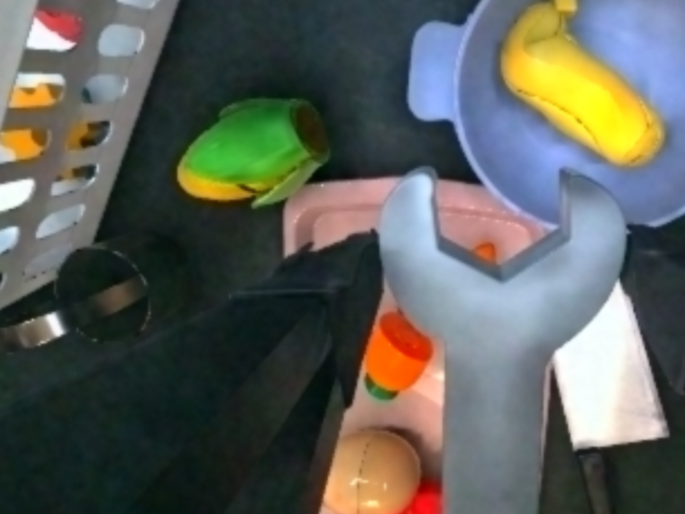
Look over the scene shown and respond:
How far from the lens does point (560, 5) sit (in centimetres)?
14.6

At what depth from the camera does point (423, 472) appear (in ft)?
0.934

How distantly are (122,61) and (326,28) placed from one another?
0.098m

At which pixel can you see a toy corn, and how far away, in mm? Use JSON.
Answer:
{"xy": [266, 147], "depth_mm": 204}

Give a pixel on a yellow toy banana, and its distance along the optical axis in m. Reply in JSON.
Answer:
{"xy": [573, 97], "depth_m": 0.146}

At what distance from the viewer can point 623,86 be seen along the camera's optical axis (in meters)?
0.141

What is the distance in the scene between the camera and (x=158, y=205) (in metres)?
0.290

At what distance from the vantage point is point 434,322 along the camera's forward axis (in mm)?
81

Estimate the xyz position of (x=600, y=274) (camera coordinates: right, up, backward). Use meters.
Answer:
(0.048, -0.003, -0.068)

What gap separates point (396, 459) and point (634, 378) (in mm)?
139

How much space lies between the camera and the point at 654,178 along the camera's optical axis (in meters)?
0.160

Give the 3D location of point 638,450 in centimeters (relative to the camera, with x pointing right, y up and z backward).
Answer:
(17.9, -11.3, -23.2)

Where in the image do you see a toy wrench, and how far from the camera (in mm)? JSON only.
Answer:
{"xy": [472, 301], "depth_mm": 77}

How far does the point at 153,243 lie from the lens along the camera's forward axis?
28.4cm

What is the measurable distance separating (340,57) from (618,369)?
231mm

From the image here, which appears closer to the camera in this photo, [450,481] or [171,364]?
[171,364]

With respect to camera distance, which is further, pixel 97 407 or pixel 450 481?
pixel 450 481

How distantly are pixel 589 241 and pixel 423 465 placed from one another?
0.251m

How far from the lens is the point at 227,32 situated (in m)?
0.237
